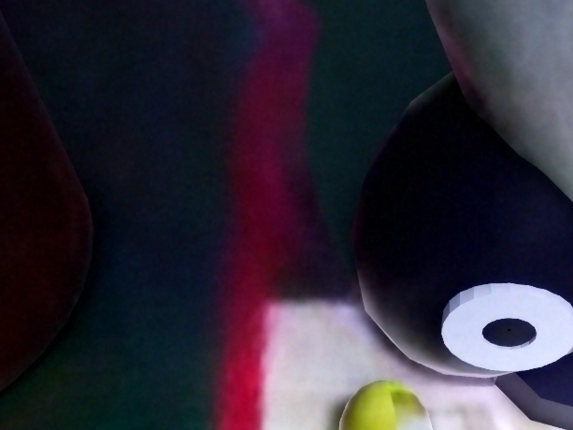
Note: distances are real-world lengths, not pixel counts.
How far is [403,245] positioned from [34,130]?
0.076 metres

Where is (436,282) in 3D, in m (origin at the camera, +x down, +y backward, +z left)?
(0.012, -0.151, -0.027)

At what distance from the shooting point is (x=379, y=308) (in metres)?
0.170

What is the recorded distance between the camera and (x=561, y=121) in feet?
0.398

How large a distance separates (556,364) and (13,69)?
0.124 meters

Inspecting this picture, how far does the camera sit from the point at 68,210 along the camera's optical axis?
188 mm

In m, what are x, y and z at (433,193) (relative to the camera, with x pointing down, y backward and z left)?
(-0.004, -0.146, -0.026)

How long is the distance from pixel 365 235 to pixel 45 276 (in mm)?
69

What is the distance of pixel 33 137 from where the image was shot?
0.168 meters

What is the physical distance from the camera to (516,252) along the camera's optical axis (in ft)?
0.462

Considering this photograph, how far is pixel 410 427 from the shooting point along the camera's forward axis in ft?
0.528

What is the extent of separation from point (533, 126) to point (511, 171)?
0.012 meters

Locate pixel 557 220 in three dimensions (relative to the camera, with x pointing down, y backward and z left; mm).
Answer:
(1, -137, -46)

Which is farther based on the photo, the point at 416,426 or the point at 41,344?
the point at 41,344

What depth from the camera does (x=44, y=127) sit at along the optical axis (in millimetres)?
177

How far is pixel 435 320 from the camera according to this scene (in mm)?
157

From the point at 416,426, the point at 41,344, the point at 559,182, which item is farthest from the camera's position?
the point at 41,344

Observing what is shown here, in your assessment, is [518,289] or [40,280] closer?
[518,289]

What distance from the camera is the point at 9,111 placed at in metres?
0.157

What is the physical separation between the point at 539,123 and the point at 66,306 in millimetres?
117

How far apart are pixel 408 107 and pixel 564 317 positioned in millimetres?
49

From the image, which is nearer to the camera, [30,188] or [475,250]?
[475,250]

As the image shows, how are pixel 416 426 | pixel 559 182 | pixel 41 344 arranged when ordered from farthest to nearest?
pixel 41 344 → pixel 416 426 → pixel 559 182
